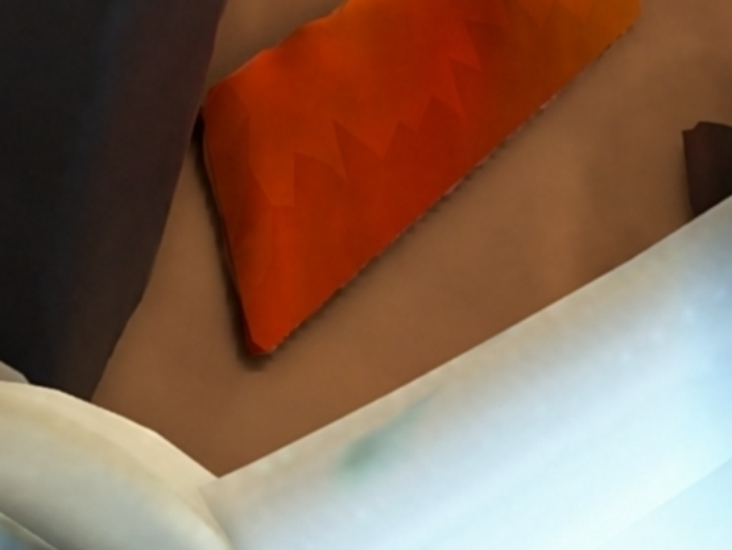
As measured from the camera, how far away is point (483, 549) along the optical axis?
17.18 inches

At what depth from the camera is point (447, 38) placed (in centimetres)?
62.5

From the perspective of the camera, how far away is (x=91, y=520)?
44.7 cm

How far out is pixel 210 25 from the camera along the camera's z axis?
22.94 inches

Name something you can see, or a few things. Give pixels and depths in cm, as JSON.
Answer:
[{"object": "orange wedge", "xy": [470, 36], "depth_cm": 62.8}]

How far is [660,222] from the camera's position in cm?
64.0

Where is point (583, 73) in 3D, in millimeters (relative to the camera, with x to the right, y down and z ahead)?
(28, -26, 645)

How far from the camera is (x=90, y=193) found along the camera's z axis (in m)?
0.550

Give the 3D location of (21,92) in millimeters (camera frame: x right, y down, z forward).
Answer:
(-37, -19, 543)

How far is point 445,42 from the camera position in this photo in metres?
0.624

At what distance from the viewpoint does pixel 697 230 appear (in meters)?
0.440
